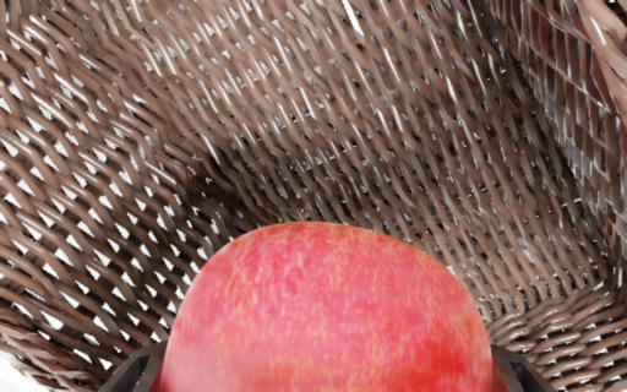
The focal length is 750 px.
The camera is separated from the spot at (194, 366) by 16.0 centimetres.
In this photo, of the brown basket at (587, 53) and the spot at (159, 82), the one closer to the camera is the brown basket at (587, 53).
Measured from the camera, the closer of the spot at (626, 297) and the spot at (506, 72) is the spot at (506, 72).
The distance separating the spot at (398, 77) and the brown basket at (587, 53) is roughly 9.5 centimetres.
The distance from the spot at (83, 324) to the spot at (626, 297) is 20.9 centimetres.
From where the picture was taken, the spot at (398, 77) is about 25.4 centimetres away.
